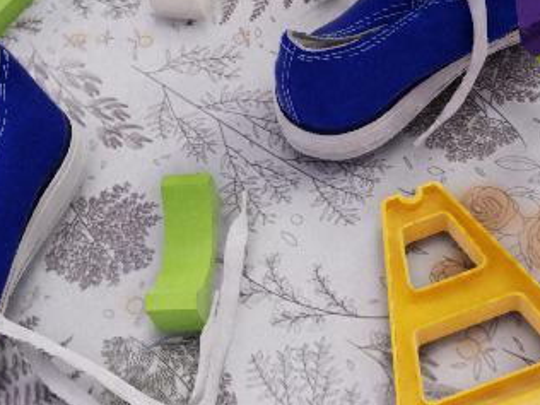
| the yellow toy trestle @ column 426, row 315 range from camera | 46.2cm |
| depth reading for the green curved block @ column 183, row 205 | 50.9cm |
| the spot at column 96, row 129 vs the spot at column 431, row 311 closest | the spot at column 431, row 311 |
| d(the green curved block @ column 183, row 205, the yellow toy trestle @ column 426, row 315) | 13.4cm |
| the spot at column 407, row 262 / the spot at column 311, row 289 distance | 4.8cm |
| d(the spot at column 431, row 311, the spot at column 96, row 129) | 22.0cm |
